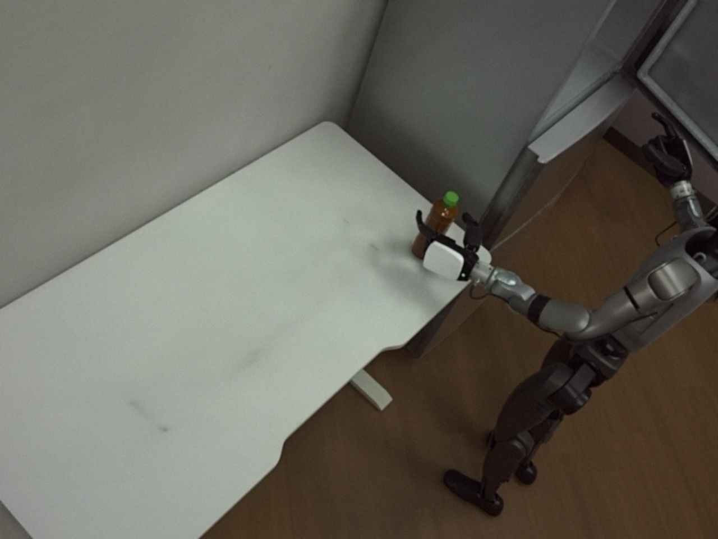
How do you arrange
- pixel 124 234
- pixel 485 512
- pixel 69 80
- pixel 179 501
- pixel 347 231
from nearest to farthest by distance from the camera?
pixel 69 80
pixel 179 501
pixel 124 234
pixel 347 231
pixel 485 512

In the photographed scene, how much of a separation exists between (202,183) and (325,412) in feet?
2.981

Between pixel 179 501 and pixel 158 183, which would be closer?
pixel 179 501

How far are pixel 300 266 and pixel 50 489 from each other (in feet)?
2.310

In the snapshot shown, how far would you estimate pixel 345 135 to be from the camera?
2.002 m

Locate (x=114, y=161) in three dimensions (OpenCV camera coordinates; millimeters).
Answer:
(-478, -210, 1429)

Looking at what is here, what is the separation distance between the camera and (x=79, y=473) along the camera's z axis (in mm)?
1305

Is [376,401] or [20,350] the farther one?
[376,401]

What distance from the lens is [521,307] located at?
1577 mm

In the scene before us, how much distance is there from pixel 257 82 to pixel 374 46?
0.402m

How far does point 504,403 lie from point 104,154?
115.8cm

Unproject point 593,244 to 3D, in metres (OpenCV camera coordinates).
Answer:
(1.000, -0.106, 3.111)

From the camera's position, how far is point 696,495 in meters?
2.512

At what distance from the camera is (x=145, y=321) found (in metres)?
1.513

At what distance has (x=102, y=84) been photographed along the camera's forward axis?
1253mm

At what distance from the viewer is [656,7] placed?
1854mm

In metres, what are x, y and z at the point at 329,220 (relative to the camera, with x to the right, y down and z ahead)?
(-0.073, -0.121, 1.807)

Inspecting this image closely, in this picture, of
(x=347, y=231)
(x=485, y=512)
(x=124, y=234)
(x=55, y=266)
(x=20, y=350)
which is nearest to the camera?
(x=20, y=350)

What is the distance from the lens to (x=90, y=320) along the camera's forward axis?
4.859ft

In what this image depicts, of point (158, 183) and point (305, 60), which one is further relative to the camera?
point (305, 60)

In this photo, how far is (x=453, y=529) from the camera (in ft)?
7.249

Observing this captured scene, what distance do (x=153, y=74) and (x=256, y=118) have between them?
42.5 cm

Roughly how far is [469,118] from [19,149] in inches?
41.12
